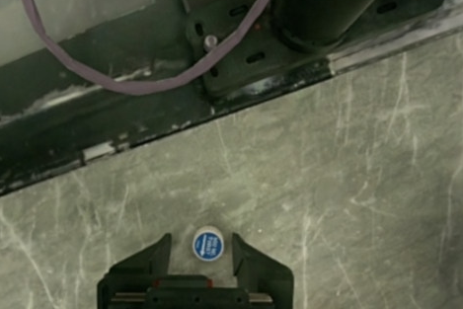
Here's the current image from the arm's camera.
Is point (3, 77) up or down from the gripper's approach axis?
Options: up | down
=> up
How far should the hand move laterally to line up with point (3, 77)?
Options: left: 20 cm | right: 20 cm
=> left: 20 cm
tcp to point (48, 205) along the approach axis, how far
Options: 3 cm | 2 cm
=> 2 cm
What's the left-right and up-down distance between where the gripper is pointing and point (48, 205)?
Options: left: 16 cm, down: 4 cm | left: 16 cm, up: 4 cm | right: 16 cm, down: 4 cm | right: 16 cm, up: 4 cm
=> left: 16 cm, up: 4 cm
